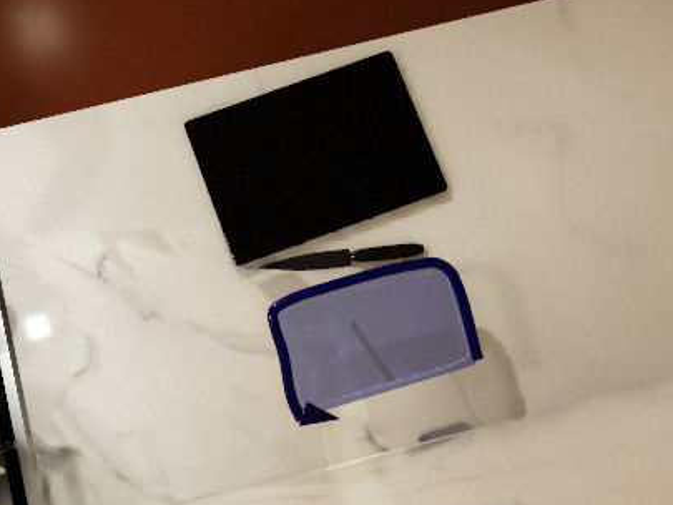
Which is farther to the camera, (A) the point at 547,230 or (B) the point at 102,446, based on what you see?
(A) the point at 547,230

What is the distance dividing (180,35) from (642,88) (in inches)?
50.51

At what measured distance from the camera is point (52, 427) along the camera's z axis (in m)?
1.106

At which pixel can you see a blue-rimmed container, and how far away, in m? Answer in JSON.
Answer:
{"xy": [392, 339], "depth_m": 1.099}

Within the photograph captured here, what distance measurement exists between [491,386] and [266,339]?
322 mm

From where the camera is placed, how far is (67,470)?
109.9cm

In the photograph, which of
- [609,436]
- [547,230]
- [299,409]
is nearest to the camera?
[609,436]

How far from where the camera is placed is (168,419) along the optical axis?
112.4cm

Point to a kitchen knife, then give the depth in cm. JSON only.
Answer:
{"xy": [328, 263], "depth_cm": 117.7}

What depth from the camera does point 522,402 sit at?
1178 mm

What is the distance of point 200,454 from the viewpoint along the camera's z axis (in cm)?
112.1

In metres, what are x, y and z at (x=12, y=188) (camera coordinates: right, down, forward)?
(-0.475, -0.094, 1.150)

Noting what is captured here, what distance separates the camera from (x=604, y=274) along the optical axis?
1.218 m

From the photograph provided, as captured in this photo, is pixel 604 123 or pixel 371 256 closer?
pixel 371 256

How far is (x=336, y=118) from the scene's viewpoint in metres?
1.203

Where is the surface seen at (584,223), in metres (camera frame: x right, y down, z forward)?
(0.356, -0.043, 1.227)

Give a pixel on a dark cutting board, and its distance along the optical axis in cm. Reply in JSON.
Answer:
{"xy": [255, 148], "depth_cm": 118.4}

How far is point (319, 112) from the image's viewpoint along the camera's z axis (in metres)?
1.203

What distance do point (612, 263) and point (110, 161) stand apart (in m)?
0.744

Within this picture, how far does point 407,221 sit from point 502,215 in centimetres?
13.8
